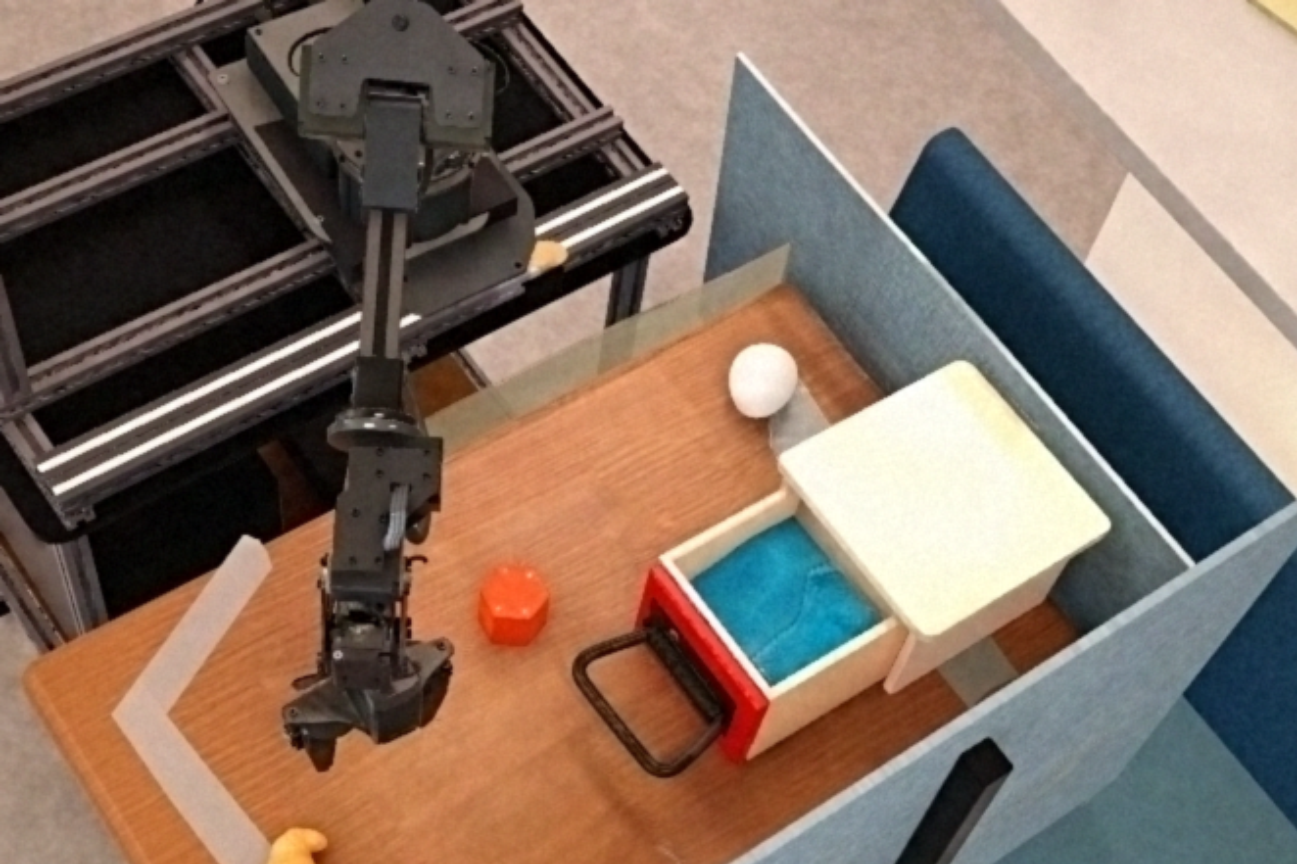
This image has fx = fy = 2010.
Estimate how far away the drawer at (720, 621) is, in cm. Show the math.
True size ~ 14.0 cm
Opposite edges: (675, 547), (789, 734)
Size in pixels = sqrt((789 - 675)**2 + (734 - 547)**2) = 219 px
Depth = focal length * true size / size in pixels = 2010 * 14.0 / 219 = 128.5 cm
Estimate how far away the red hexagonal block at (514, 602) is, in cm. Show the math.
True size ~ 5.3 cm
Opposite edges: (514, 564), (514, 646)
Size in pixels = 646 - 564 = 82 px
Depth = focal length * true size / size in pixels = 2010 * 5.3 / 82 = 129.9 cm
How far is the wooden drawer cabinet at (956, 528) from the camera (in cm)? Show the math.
True size ~ 17.1 cm
Opposite edges: (887, 397), (1007, 623)
Size in pixels = sqrt((1007 - 887)**2 + (623 - 397)**2) = 256 px
Depth = focal length * true size / size in pixels = 2010 * 17.1 / 256 = 134.3 cm
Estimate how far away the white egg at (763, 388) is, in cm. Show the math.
True size ~ 5.0 cm
Opposite edges: (763, 344), (763, 417)
Size in pixels = 417 - 344 = 73 px
Depth = focal length * true size / size in pixels = 2010 * 5.0 / 73 = 137.7 cm
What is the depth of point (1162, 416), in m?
1.493
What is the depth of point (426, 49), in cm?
106.0
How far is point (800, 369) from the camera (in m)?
1.429
